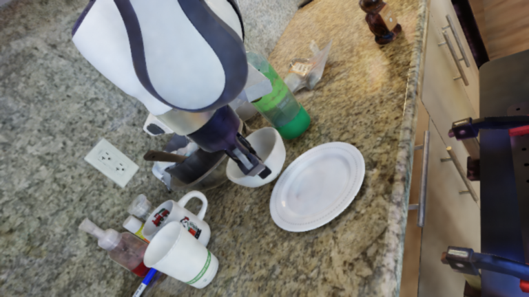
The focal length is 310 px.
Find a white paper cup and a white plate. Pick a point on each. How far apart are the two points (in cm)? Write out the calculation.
White paper cup: pixel (197, 270), depth ≈ 53.8 cm
White plate: pixel (322, 181), depth ≈ 54.2 cm
Difference in the image plane ≈ 26.3 cm
Depth difference = 54.2 - 53.8 = 0.4 cm
Straight-line distance = √(difference in the image plane² + depth difference²) = √(26.3² + 0.4²) = 26.3 cm
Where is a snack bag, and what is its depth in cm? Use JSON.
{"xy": [304, 75], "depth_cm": 85.9}
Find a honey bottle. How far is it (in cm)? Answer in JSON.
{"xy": [379, 12], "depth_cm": 69.2}
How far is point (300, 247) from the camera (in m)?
0.479
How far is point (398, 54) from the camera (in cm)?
67.1
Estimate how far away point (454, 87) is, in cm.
96.5
